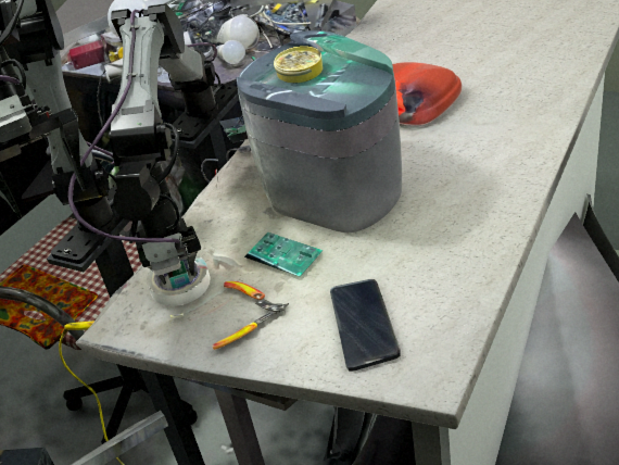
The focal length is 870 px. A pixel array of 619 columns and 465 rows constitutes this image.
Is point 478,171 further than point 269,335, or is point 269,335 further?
point 478,171

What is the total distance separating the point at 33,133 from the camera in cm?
110.8

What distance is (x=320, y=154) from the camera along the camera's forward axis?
1400 millimetres

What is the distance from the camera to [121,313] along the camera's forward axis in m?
1.433

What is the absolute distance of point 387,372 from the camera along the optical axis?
1.260 m

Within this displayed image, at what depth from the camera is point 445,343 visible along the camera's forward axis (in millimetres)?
1285

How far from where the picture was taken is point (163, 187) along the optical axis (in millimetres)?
1340

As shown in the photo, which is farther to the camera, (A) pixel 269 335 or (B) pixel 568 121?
(B) pixel 568 121

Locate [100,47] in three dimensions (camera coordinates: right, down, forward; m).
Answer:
(-0.534, -0.473, 2.221)

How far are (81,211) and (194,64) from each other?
1.203ft

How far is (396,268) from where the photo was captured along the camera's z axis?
55.94 inches

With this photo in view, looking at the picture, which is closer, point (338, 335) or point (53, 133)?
point (338, 335)

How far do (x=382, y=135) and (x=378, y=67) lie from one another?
4.58 inches

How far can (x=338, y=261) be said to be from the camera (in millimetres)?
1455

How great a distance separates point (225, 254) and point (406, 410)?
0.457 metres

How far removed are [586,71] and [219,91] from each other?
769 mm

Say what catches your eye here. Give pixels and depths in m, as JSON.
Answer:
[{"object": "large grey container", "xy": [354, 151], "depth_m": 1.390}, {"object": "black smartphone", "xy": [379, 339], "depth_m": 1.297}, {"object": "round shallow tin", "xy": [304, 59], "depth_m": 1.453}, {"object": "clear tape roll", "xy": [194, 286], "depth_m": 1.418}]

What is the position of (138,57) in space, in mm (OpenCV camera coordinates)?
(-268, -275, 1363)
